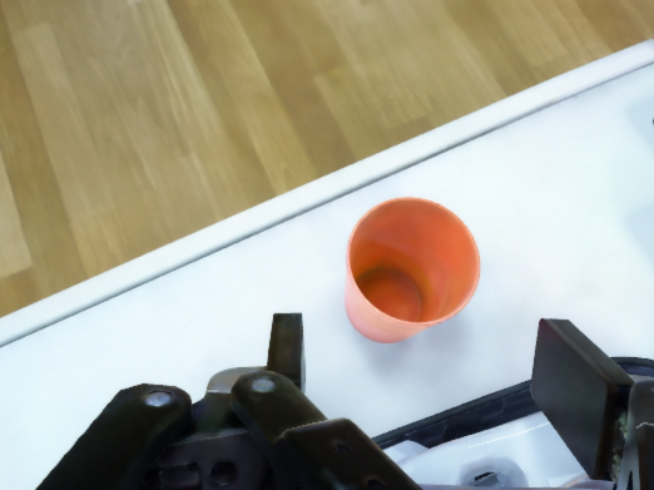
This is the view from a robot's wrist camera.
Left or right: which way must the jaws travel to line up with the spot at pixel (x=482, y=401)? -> right
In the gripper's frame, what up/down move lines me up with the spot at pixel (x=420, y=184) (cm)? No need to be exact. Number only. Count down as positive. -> -2
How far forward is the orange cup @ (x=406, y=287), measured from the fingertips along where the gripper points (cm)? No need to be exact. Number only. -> 8
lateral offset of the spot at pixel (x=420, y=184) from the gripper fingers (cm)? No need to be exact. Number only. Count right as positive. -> +2
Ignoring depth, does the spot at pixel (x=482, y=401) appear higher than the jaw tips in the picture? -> no
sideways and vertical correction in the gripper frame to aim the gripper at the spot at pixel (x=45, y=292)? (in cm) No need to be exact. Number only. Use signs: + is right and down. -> -17, +5
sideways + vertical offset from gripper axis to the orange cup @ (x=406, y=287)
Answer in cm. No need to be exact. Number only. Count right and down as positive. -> +1, +1
